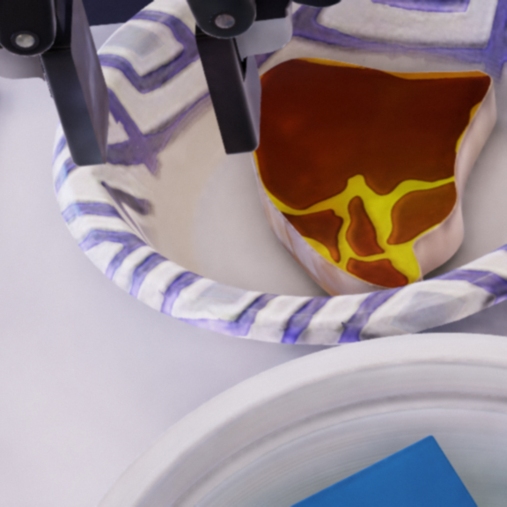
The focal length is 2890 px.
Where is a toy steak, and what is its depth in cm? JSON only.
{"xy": [329, 146], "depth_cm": 75.4}
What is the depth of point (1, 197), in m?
0.795
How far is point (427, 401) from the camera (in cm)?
64.6
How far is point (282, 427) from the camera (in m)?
0.649
